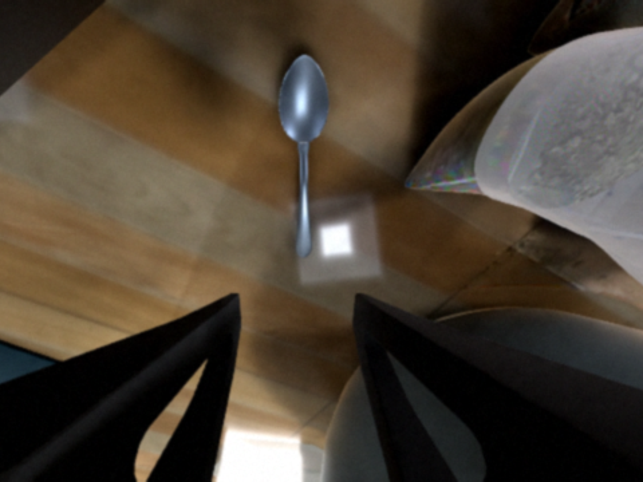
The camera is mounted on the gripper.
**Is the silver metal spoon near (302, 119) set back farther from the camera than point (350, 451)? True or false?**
False.

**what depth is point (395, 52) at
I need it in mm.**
156

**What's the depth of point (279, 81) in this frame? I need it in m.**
0.154

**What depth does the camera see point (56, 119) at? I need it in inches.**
5.7

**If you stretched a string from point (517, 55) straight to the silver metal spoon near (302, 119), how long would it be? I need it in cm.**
12.8

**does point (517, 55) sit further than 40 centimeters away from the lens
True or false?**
False.

